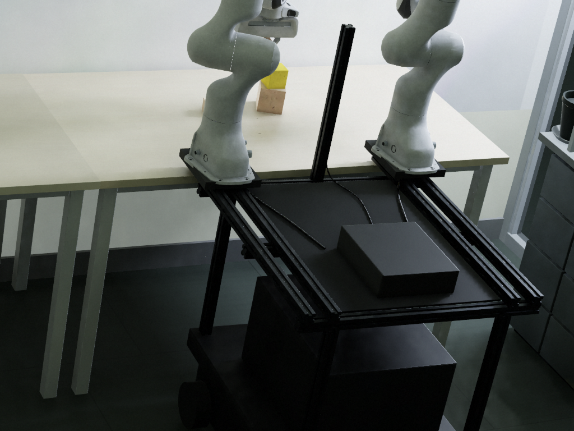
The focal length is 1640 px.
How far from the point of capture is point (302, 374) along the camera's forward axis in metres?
4.44

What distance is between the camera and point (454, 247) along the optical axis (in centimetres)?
455.5

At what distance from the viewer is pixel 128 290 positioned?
18.084ft

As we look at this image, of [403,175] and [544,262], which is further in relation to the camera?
[544,262]

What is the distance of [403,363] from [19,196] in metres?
1.15

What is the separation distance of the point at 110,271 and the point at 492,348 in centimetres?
167.5

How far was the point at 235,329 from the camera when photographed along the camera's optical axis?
4.94 m

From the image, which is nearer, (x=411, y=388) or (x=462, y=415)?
(x=411, y=388)

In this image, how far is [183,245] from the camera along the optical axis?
567.4cm

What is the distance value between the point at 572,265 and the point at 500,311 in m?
1.09

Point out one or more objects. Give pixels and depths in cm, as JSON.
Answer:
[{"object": "largest wooden cube", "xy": [276, 97], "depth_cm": 512.3}, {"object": "black box", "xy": [417, 271], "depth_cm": 425.0}]

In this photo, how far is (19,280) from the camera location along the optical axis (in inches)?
211.30

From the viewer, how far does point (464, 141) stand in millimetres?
5229

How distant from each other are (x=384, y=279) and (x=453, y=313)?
212 mm

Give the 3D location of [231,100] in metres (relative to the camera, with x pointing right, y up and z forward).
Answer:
(-0.152, 0.318, 4.528)

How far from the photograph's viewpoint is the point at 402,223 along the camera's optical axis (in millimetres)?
4472

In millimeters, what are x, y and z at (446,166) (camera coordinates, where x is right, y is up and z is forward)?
(494, 152, 5084)
